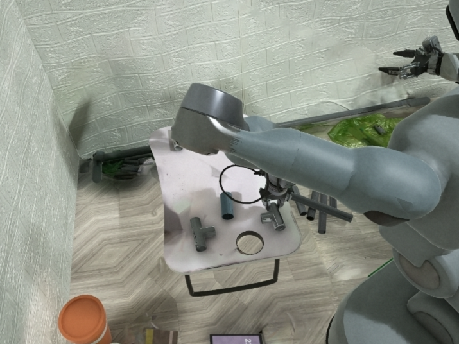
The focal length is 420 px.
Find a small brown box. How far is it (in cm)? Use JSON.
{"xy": [153, 337], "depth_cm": 130.8}
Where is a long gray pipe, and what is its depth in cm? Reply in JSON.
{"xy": [310, 202], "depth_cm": 153.6}
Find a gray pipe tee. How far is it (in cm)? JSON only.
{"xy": [270, 217], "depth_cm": 122.0}
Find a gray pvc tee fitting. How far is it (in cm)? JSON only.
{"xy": [208, 230], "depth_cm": 122.6}
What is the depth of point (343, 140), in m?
1.793
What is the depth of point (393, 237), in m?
0.943
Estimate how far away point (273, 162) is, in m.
0.685
